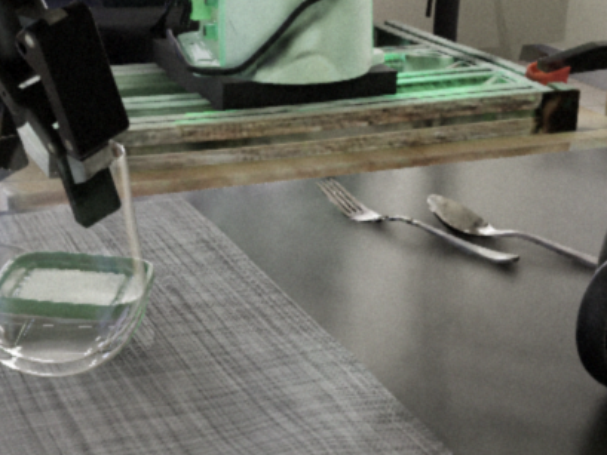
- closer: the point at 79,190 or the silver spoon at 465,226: The point at 79,190.
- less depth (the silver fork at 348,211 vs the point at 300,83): The silver fork at 348,211.
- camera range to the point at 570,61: 136.0 cm.
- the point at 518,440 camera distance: 70.3 cm.
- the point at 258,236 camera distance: 98.9 cm.
